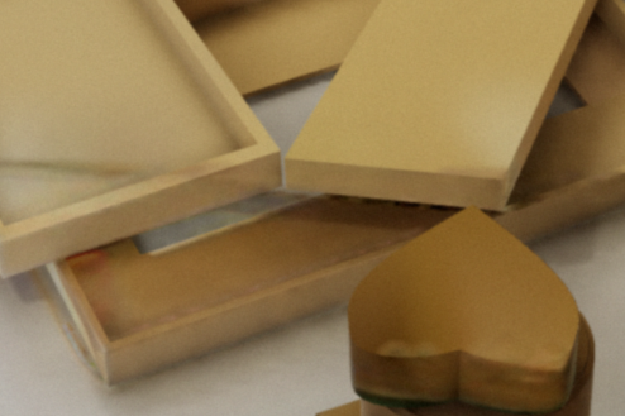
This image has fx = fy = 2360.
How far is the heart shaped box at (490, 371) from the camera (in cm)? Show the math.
True span ≈ 7.6 cm
Opposite edges: (350, 378), (575, 367)
Span in pixels = √((575 − 350)² + (378 − 367)²) = 225 px
Depth = focal length × true span ÷ span in pixels = 2360 × 7.6 ÷ 225 = 79.7 cm
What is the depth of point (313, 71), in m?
1.073
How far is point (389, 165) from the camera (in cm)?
97.6
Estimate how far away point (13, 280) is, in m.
0.996
